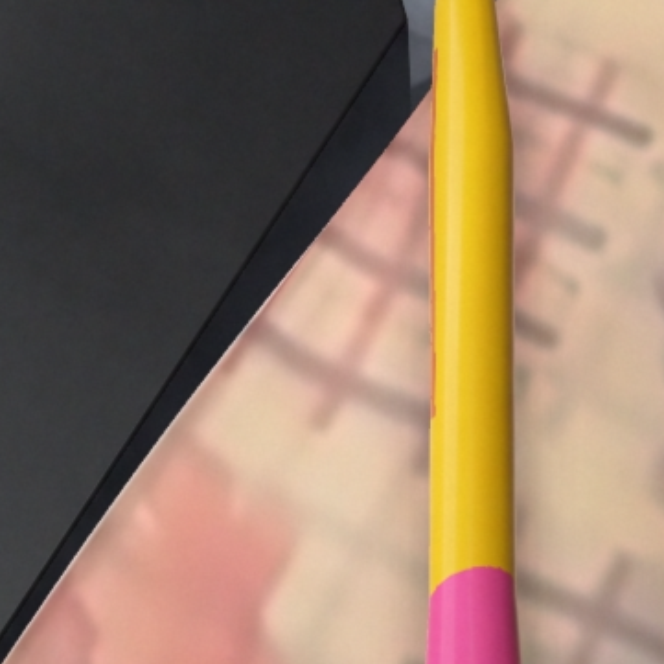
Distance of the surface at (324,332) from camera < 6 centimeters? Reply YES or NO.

NO

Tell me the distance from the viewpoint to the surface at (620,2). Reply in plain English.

Its depth is about 14.3 centimeters.

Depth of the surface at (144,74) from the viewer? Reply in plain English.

I'd say 70.1 centimeters.

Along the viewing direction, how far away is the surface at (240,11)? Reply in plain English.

About 70.7 centimeters from the camera.

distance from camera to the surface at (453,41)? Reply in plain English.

13.2 centimeters, roughly.

